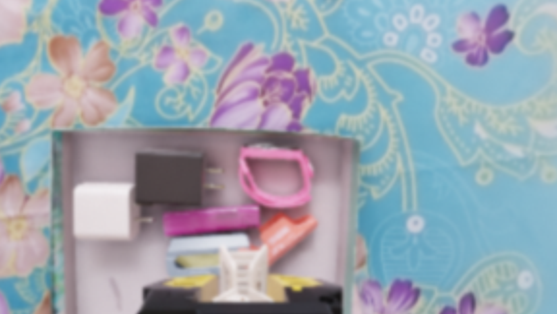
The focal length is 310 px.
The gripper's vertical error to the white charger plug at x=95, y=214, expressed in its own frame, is 1.3 inches up.
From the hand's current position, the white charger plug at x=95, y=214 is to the left.
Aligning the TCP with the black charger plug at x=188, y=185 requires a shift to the left.
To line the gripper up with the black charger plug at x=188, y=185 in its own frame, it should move 1.6 inches left and 2.2 inches up.
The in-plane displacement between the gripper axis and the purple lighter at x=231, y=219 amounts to 0.4 inches left and 0.9 inches up.
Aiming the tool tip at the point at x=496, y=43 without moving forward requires 8.0 inches right and 6.5 inches up.
